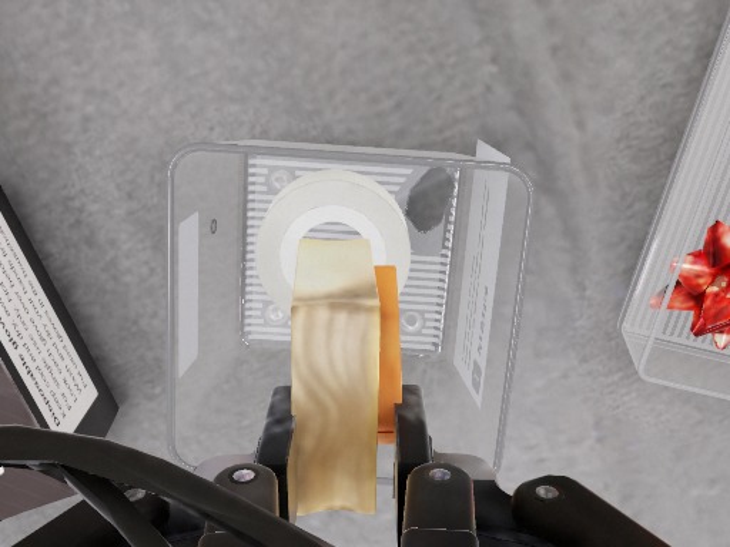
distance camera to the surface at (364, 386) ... 18.0 centimeters.
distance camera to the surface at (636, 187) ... 30.6 centimeters.
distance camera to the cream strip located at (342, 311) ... 17.6 centimeters.
